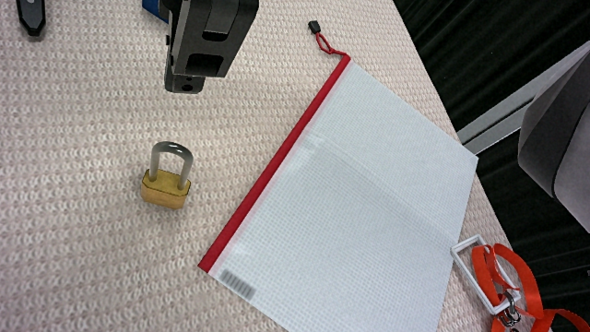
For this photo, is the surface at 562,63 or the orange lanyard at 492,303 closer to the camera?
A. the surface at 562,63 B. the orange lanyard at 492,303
B
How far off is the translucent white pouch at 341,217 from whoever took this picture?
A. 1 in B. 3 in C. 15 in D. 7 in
C
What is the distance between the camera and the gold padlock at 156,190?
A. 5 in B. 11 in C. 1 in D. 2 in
B
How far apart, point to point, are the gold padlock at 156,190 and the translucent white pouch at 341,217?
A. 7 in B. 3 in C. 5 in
A
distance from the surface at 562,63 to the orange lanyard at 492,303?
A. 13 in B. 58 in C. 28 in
A
